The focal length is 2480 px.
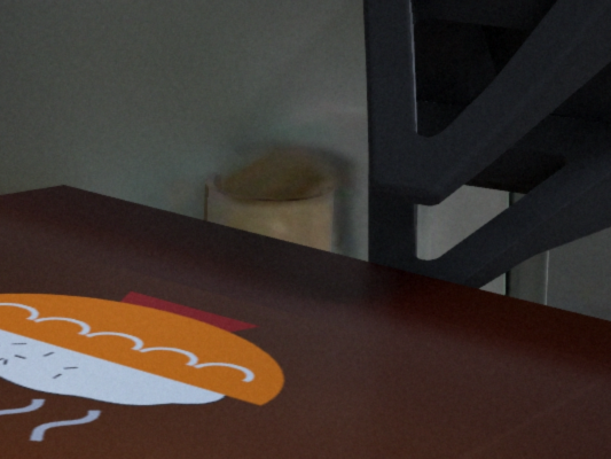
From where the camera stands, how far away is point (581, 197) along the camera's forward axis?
0.541 m

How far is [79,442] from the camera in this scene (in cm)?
42.3

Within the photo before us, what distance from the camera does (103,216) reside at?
547 mm

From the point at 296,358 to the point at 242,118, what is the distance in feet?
4.066

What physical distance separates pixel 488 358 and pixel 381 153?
56mm

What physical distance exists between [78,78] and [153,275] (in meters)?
1.226

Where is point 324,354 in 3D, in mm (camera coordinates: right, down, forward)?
(4, 23, 469)

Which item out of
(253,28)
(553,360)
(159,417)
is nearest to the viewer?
(159,417)

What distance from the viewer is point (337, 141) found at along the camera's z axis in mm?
1687

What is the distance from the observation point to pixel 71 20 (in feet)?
5.606

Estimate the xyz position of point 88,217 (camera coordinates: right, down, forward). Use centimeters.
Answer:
(-4.8, -0.3, 54.5)

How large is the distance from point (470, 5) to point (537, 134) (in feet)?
0.128

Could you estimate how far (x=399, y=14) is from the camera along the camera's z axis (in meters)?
0.527

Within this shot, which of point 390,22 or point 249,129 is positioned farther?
point 249,129

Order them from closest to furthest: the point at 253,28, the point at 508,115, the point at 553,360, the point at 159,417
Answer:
the point at 159,417 → the point at 553,360 → the point at 508,115 → the point at 253,28

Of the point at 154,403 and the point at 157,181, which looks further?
the point at 157,181

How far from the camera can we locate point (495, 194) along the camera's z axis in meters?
2.017

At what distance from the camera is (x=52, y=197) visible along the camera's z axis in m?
0.558

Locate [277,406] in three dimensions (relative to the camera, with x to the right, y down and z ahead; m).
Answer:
(-0.005, 0.031, 0.442)

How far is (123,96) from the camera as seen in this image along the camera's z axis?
67.69 inches

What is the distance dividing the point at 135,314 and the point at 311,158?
121.3 cm

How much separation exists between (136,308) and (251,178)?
4.022 feet

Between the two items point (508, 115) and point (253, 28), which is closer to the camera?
point (508, 115)
